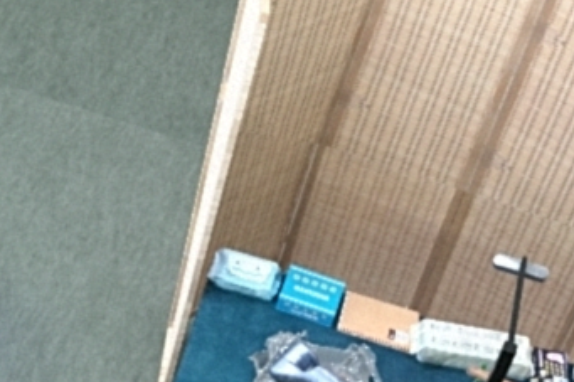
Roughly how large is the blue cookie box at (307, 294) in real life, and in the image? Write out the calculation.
Actual size ≈ 15.8 cm
Opposite edges: (283, 286), (338, 305)
Size in pixels = √((338 − 283)² + (305 − 286)²) = 58 px
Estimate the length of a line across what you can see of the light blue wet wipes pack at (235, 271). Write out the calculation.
Actual size ≈ 18.9 cm
Opposite edges: (212, 265), (279, 284)
Size in pixels = √((279 − 212)² + (284 − 265)²) = 70 px
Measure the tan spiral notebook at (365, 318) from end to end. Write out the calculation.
Actual size ≈ 19.9 cm
Opposite edges: (341, 311), (410, 331)
Size in pixels = √((410 − 341)² + (331 − 311)²) = 72 px
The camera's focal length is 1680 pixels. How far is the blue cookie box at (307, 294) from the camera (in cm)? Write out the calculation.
Depth = focal length × actual size / size in pixels = 1680 × 15.8 / 58 = 457.7 cm
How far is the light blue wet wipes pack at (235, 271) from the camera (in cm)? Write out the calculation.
Depth = focal length × actual size / size in pixels = 1680 × 18.9 / 70 = 453.6 cm
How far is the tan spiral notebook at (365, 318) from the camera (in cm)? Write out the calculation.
Depth = focal length × actual size / size in pixels = 1680 × 19.9 / 72 = 464.3 cm
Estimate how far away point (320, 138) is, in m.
5.26
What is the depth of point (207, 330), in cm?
448.3
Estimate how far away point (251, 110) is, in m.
4.83
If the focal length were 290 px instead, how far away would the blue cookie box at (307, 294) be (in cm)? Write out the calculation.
Depth = focal length × actual size / size in pixels = 290 × 15.8 / 58 = 79.0 cm
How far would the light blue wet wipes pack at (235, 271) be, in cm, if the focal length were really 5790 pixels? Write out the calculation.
Depth = focal length × actual size / size in pixels = 5790 × 18.9 / 70 = 1563.3 cm
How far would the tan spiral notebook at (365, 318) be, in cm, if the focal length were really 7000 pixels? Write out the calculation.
Depth = focal length × actual size / size in pixels = 7000 × 19.9 / 72 = 1934.7 cm
